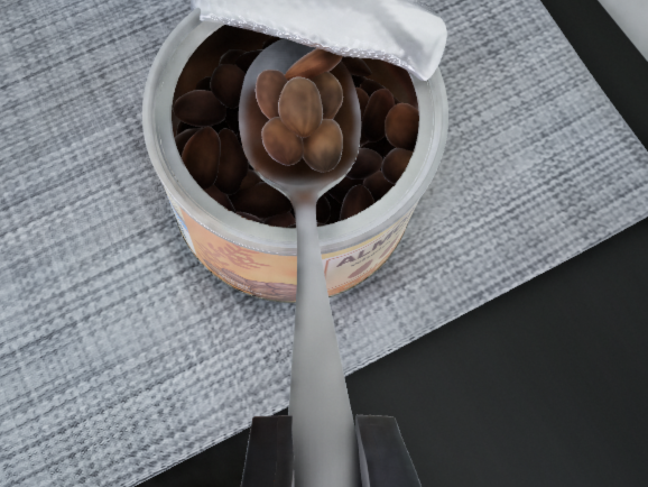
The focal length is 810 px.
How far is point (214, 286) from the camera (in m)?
0.273
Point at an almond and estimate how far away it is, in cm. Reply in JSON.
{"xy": [327, 136], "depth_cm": 22.1}
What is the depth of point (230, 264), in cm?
24.2
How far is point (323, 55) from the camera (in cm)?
23.6
